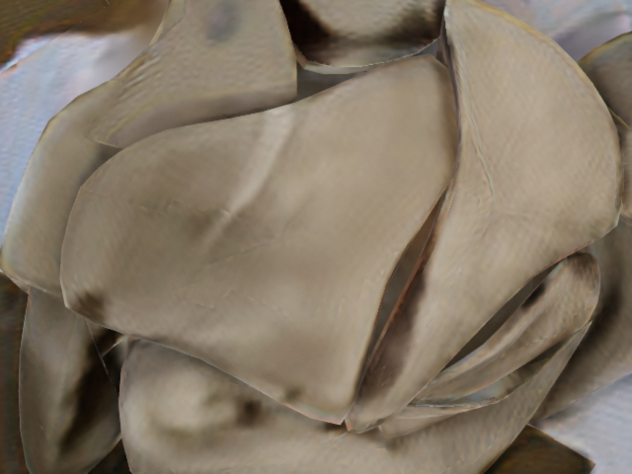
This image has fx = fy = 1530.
Distance of the surface at (x=591, y=180) from camera < 580 mm? True or false?
Answer: True.
Let me know the depth of the surface at (x=458, y=441). In mm, please.
Answer: 411 mm.
What's the z-distance of the surface at (x=573, y=6) from the camera? In mm, please.
Answer: 510 mm.
how far between the surface at (x=118, y=426) and the surface at (x=581, y=161)
In mm, please.
Answer: 150 mm.
I want the one farther from the camera, the surface at (x=118, y=426) or the surface at (x=315, y=300).
Answer: The surface at (x=118, y=426).
From the camera, how far is the surface at (x=581, y=161)? In mm, please.
Answer: 395 mm.
